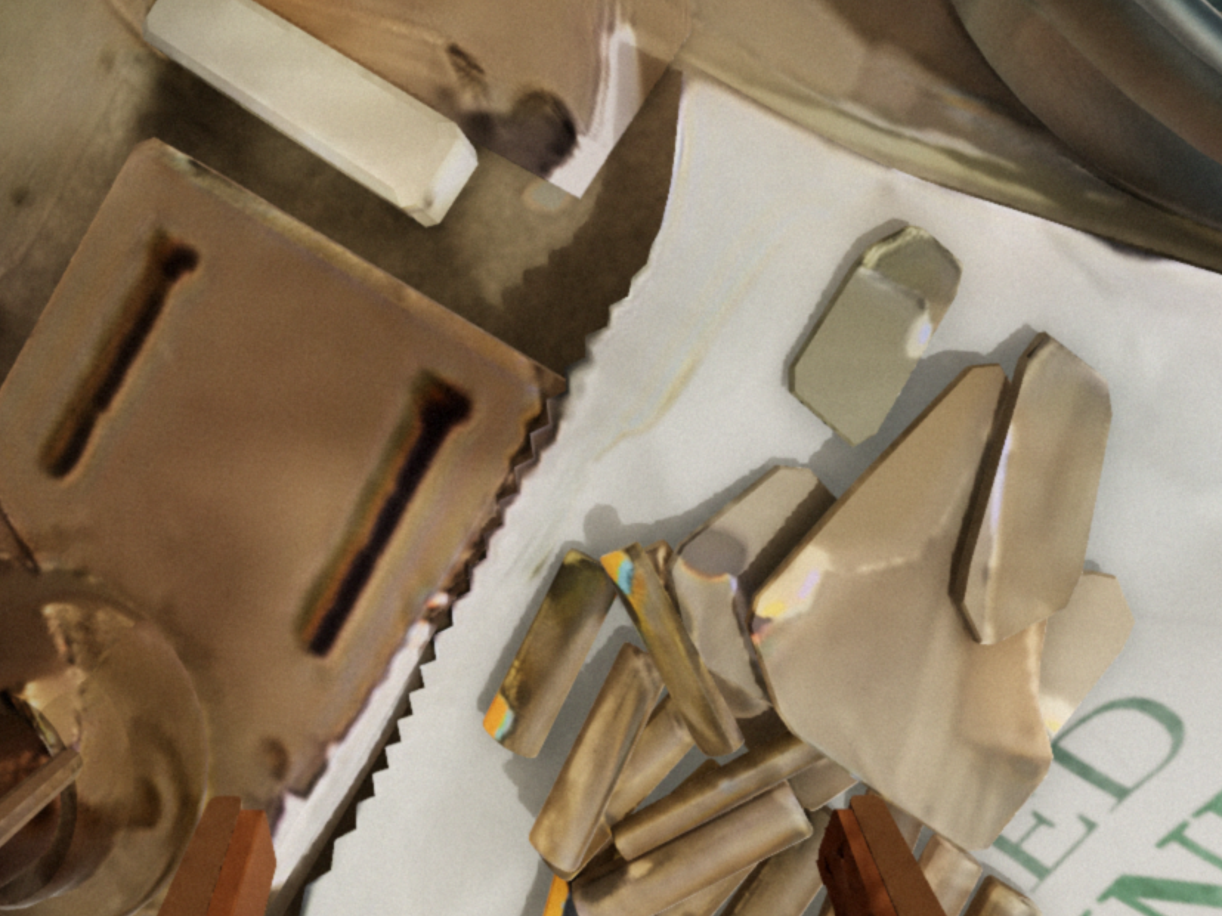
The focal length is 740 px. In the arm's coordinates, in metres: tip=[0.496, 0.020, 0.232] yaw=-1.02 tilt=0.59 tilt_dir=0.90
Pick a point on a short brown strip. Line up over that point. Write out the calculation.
Short brown strip: at (545, 693)
Where the gripper would land: (623, 595)
Gap right in the image ~ -0.027 m
Gap up in the image ~ -0.034 m
Image right, in the arm's axes = (cos(yaw), sin(yaw)) = (cos(-1.02), sin(-1.02)) = (0.523, -0.852)
Image up, in the arm's axes = (-sin(yaw), cos(yaw)) = (0.852, 0.523)
Move = gap right * image right + gap up * image up = -0.027 * (0.523, -0.852) + (-0.034) * (0.852, 0.523) = (-0.043, 0.005) m
New position = tip + move = (0.496, 0.020) + (-0.043, 0.005) = (0.453, 0.025) m
Length of the move = sqrt((-0.043)**2 + 0.005**2) = 0.043 m
Lined up to begin with (within 0.02 m)? 0.043 >= 0.02, so no
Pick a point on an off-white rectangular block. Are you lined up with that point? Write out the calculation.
Off-white rectangular block: at (420, 151)
Where the gripper would land: (623, 595)
Gap right in the image ~ -0.067 m
Gap up in the image ~ 0.148 m
Image right, in the arm's axes = (cos(yaw), sin(yaw)) = (cos(-1.02), sin(-1.02)) = (0.523, -0.852)
Image up, in the arm's axes = (-sin(yaw), cos(yaw)) = (0.852, 0.523)
Move = gap right * image right + gap up * image up = -0.067 * (0.523, -0.852) + 0.148 * (0.852, 0.523) = (0.091, 0.134) m
New position = tip + move = (0.496, 0.020) + (0.091, 0.134) = (0.587, 0.154) m
Length of the move = sqrt(0.091**2 + 0.134**2) = 0.162 m
Lined up (within 0.02 m)? 0.162 >= 0.02, so no
